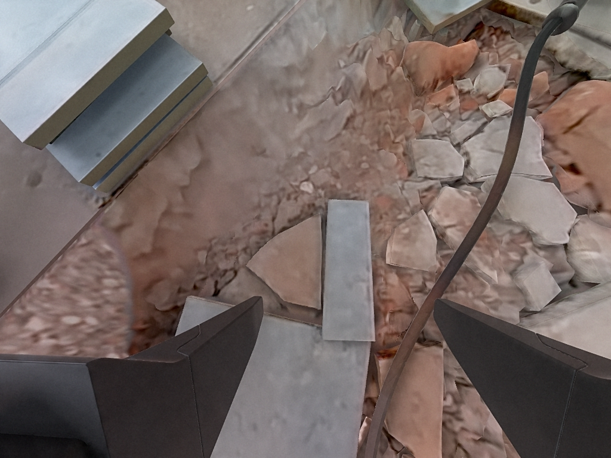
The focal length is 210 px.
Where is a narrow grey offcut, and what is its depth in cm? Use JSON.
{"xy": [346, 253], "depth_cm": 15.0}
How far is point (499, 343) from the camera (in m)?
0.07
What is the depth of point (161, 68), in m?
0.13
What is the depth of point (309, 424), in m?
0.13
